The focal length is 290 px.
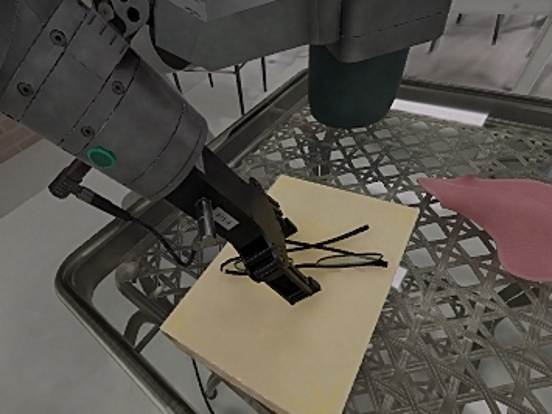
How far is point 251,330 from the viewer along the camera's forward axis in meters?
0.225

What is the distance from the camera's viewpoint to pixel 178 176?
0.144 metres

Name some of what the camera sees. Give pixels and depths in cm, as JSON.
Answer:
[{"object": "black framed eyeglasses", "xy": [377, 257], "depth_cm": 24.8}, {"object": "pink cloth", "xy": [537, 229], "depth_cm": 29.9}]

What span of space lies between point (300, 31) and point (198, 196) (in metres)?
0.090

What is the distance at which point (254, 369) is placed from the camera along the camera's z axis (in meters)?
0.202

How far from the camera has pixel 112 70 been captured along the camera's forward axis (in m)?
0.114

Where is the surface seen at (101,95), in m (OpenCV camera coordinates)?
(-0.071, -0.041, 0.114)

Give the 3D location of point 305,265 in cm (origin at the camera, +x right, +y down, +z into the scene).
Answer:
(2.0, 5.8, 25.8)

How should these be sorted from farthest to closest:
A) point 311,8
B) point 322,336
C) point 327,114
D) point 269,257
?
point 327,114
point 322,336
point 269,257
point 311,8

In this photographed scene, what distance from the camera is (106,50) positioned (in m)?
0.111

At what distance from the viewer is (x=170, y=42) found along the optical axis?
118 mm

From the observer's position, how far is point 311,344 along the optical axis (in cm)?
21.6

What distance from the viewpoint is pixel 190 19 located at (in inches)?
4.54

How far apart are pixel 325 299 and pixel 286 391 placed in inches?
3.13

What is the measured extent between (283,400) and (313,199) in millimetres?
203

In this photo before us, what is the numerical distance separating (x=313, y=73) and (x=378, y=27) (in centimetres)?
37.1

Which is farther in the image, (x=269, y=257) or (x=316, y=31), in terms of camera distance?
(x=269, y=257)

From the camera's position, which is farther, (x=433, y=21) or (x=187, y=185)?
(x=187, y=185)
